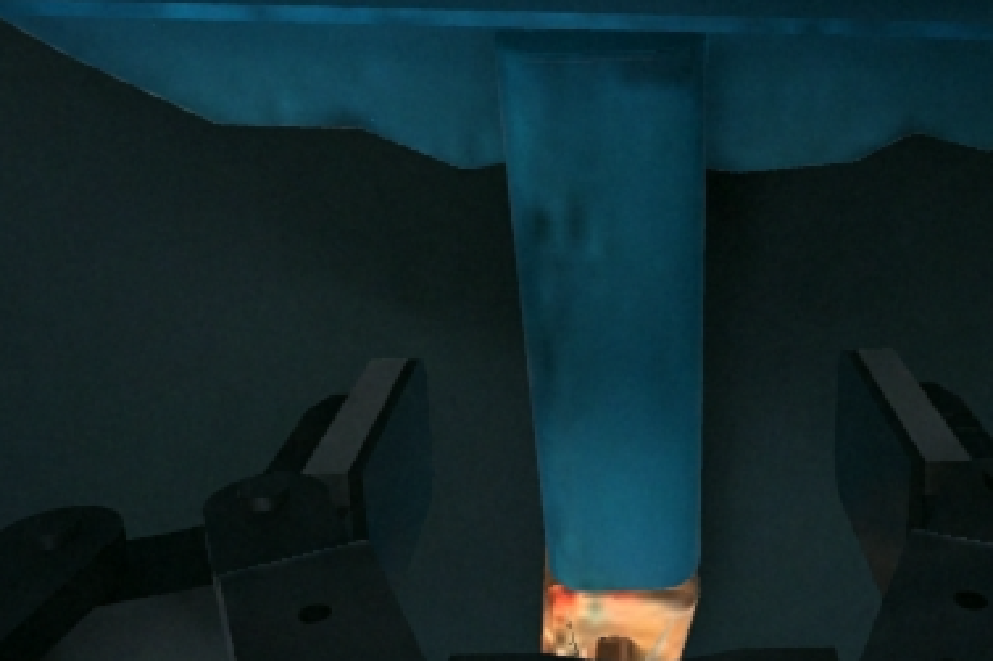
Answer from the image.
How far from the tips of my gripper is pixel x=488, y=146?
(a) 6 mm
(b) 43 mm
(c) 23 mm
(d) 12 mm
(b)

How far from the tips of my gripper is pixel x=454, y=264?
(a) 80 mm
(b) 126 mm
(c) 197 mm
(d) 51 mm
(d)

